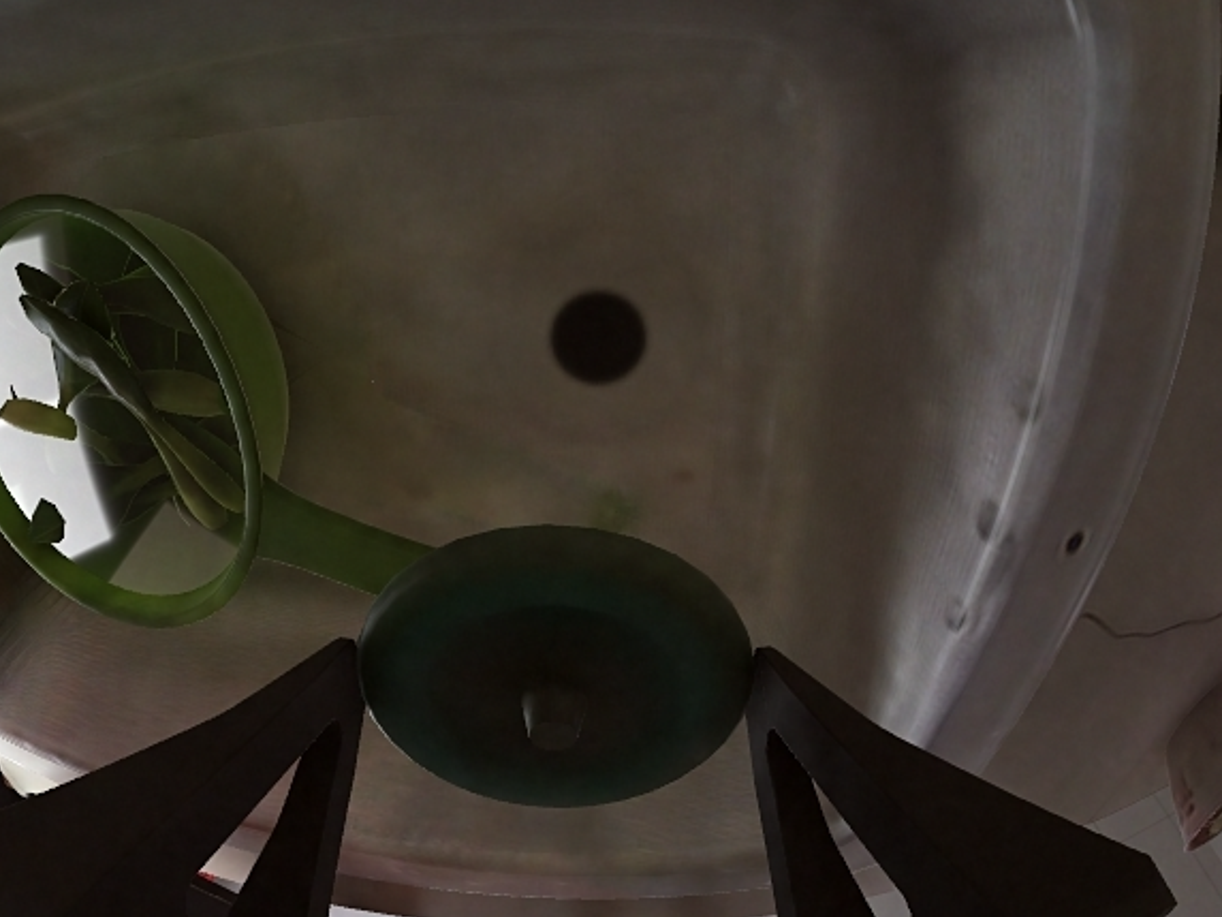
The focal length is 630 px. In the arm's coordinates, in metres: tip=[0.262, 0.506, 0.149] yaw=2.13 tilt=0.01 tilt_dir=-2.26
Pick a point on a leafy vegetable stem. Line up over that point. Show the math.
Leafy vegetable stem: at (13, 409)
Spot straight below the gripper: (567, 368)
Gap right in the picture ≈ -0.211 m
Gap up in the picture ≈ 0.014 m (measured parallel to the ground, though from here the point appears below the landing spot)
Picture right, in the arm's axes = (cos(yaw), sin(yaw)) = (cos(2.13), sin(2.13)) = (-0.531, 0.848)
Picture up, in the arm's axes = (-sin(yaw), cos(yaw)) = (-0.848, -0.531)
Move = gap right * picture right + gap up * picture up = -0.211 * (-0.531, 0.848) + 0.014 * (-0.848, -0.531) = (0.100, -0.186) m
New position = tip + move = (0.262, 0.506) + (0.100, -0.186) = (0.362, 0.320) m
Length of the move = sqrt(0.100^2 + (-0.186)^2) = 0.211 m
Lined up already (within 0.02 m)? 0.211 >= 0.02, so no
